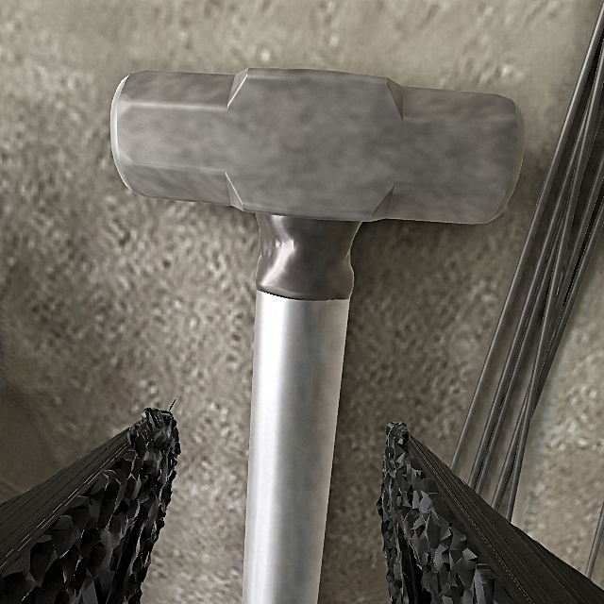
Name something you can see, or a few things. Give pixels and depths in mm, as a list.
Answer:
- sledgehammer (421, 157): 92 mm
- straight spoke (573, 252): 121 mm

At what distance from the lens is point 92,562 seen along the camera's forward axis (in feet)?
0.203

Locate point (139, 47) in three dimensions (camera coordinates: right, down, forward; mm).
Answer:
(-41, -65, 117)

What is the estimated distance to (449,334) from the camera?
0.434 feet

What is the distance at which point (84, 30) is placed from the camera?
116 millimetres

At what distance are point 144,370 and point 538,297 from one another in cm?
11.6

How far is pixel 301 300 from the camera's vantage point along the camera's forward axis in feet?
0.342

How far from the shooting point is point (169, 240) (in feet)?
0.426

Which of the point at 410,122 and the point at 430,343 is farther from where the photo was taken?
the point at 430,343

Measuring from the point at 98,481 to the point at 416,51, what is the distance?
0.377 ft

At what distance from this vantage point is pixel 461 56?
0.371 ft

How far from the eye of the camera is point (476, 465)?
140mm

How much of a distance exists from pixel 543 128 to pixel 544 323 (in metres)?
0.051

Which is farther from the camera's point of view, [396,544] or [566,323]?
[566,323]

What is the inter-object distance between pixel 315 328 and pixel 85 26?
9.6 centimetres

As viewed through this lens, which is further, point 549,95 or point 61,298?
point 61,298

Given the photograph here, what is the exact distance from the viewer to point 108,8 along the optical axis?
0.115 metres

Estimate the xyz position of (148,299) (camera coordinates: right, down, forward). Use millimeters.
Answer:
(-45, -1, 135)
